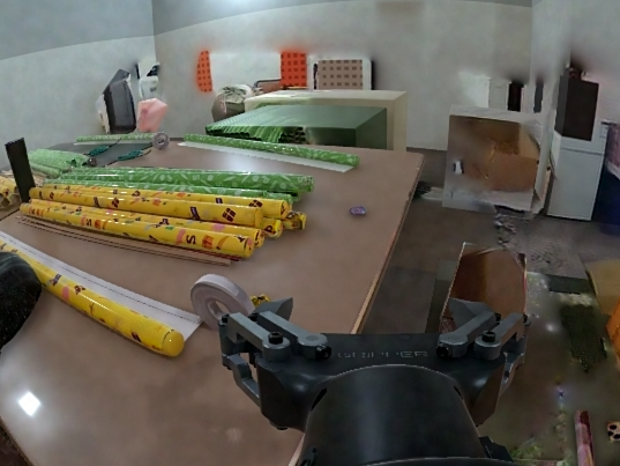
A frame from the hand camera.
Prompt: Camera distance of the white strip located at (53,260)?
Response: Approximately 47.9 cm.

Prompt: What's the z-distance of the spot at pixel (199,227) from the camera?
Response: That's 51.0 cm.

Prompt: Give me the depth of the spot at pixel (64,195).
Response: Its depth is about 63.8 cm.

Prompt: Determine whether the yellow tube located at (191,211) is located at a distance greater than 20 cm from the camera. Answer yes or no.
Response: yes

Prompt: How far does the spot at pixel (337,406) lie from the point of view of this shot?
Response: Maybe 7.7 cm.

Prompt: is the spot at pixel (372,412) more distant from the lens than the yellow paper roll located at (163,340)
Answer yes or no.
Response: no

